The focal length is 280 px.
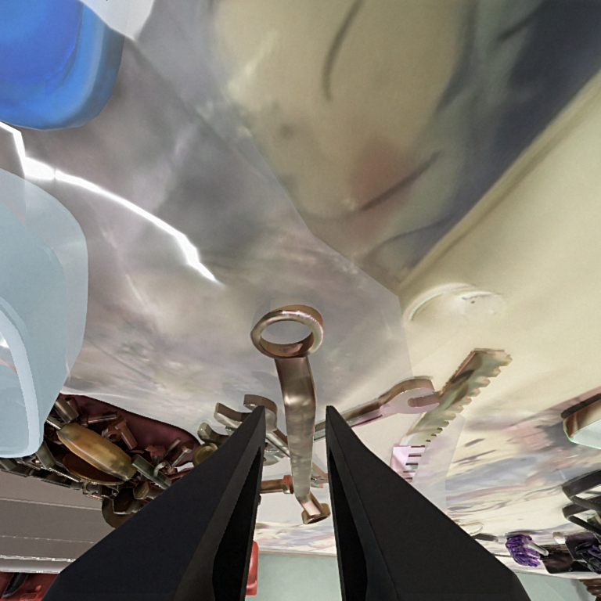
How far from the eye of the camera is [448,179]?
81 mm

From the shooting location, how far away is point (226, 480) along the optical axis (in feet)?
0.210

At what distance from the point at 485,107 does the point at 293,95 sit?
0.048 m

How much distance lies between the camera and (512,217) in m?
0.089

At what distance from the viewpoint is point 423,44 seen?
0.062m

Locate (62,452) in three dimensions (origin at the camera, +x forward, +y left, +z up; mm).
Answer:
(164, 139, -89)

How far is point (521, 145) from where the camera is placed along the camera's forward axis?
7.5 cm

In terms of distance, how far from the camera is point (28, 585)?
29.0 cm

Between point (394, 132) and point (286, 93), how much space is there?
29mm

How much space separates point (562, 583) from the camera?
100.3cm

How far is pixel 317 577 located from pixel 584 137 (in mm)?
916

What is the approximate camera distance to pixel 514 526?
1.381 feet

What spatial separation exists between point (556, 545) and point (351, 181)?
82.6 centimetres

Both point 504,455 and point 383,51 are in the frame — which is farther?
point 504,455

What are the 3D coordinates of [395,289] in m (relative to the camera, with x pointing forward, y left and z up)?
(0.109, -0.037, 0.004)

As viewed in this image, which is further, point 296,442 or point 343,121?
point 296,442

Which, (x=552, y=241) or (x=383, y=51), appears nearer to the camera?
(x=383, y=51)

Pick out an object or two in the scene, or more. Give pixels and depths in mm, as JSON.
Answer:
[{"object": "toothed metal strip", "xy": [426, 422], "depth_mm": 181}, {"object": "open end wrench", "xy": [385, 408], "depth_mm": 159}, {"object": "rusty ring wrench", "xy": [300, 393], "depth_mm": 119}]
